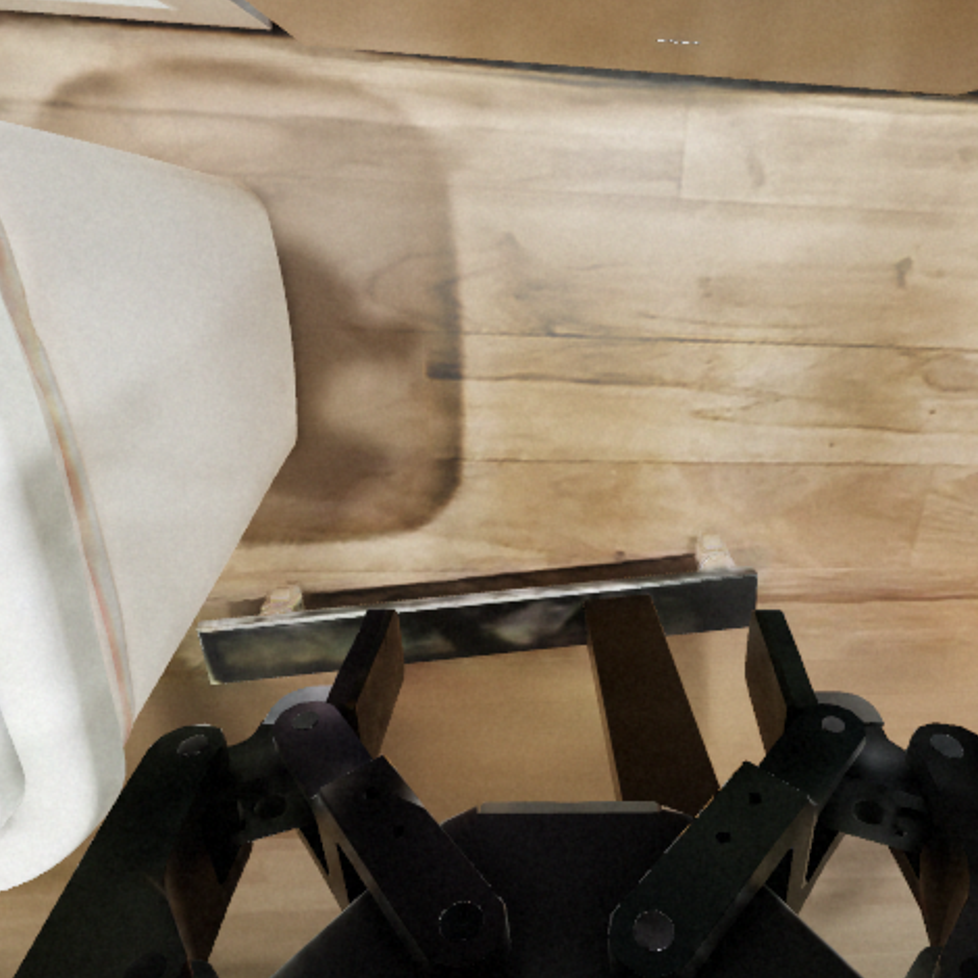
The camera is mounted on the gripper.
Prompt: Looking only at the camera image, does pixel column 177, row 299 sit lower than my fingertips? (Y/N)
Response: N

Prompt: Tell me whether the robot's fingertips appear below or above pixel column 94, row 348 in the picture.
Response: below

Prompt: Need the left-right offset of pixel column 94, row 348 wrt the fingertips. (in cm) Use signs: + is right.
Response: -25.5

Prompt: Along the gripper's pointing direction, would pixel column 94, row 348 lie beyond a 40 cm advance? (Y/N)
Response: N

